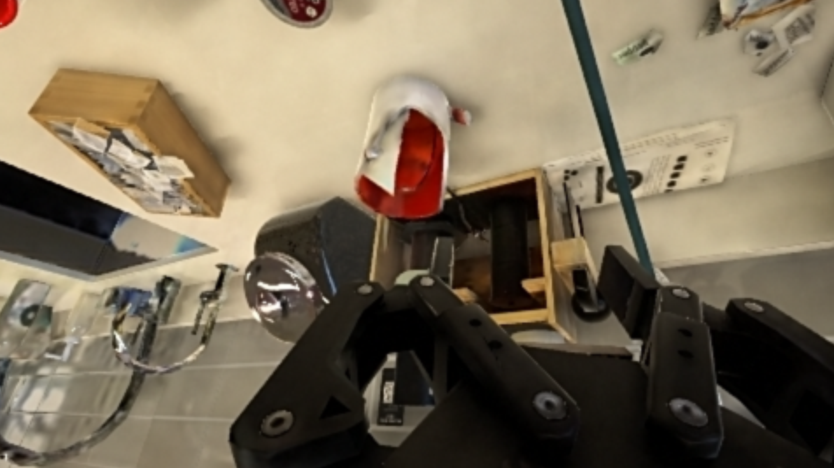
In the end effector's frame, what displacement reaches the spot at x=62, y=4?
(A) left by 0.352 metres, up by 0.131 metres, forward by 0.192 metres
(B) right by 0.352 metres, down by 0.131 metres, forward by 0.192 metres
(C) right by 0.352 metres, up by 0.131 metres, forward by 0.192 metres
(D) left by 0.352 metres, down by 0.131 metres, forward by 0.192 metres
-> A
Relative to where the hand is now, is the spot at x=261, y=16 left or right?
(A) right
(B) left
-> B
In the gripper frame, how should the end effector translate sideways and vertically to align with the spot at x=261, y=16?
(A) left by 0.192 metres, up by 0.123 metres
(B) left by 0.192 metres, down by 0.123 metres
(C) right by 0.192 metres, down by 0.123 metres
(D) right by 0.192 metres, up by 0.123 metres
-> A
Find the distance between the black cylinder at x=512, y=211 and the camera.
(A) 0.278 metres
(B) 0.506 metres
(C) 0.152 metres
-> B
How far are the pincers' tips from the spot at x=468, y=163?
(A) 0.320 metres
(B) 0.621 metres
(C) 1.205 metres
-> A
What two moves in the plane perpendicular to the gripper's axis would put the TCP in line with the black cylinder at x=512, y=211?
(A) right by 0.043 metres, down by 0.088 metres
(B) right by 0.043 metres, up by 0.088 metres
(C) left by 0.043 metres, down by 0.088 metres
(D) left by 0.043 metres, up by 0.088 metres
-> A
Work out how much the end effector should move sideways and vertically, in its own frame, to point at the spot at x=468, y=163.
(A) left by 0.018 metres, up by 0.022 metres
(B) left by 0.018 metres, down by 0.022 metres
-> B
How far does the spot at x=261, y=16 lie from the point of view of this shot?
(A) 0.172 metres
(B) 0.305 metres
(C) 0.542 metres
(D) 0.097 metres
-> B
